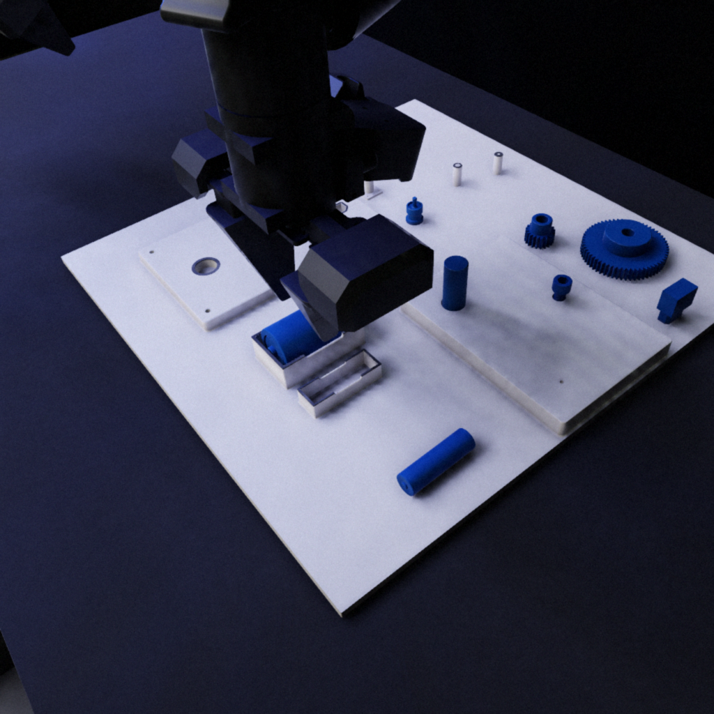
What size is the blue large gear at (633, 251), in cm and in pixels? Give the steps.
Real size: about 6.2 cm
Opposite edges: (582, 239), (666, 260)
Apparent size = sqrt((666 - 582)^2 + (260 - 239)^2) = 87 px
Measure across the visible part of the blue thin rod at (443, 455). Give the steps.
Real size: about 5.1 cm
Opposite edges: (401, 488), (471, 435)
Apparent size = sqrt((471 - 401)^2 + (488 - 435)^2) = 88 px
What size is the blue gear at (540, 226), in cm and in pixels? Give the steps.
Real size: about 2.6 cm
Opposite edges: (537, 247), (543, 213)
Apparent size = sqrt((543 - 537)^2 + (247 - 213)^2) = 35 px
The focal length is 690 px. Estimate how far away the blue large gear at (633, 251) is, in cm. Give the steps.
Distance = focal length * real size / apparent size = 690 * 6.2 / 87 = 49.2 cm
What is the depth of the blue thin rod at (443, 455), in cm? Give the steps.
Distance = focal length * real size / apparent size = 690 * 5.1 / 88 = 40.0 cm
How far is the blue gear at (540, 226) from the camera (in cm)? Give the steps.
Distance = focal length * real size / apparent size = 690 * 2.6 / 35 = 51.3 cm
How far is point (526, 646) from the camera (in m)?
0.342
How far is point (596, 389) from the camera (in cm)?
42.3
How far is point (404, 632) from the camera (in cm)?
35.0
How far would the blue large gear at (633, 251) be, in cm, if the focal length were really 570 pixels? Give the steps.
Distance = focal length * real size / apparent size = 570 * 6.2 / 87 = 40.6 cm
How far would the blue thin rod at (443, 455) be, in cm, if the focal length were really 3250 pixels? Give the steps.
Distance = focal length * real size / apparent size = 3250 * 5.1 / 88 = 188.4 cm
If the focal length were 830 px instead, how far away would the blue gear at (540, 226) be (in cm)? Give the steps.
Distance = focal length * real size / apparent size = 830 * 2.6 / 35 = 61.7 cm
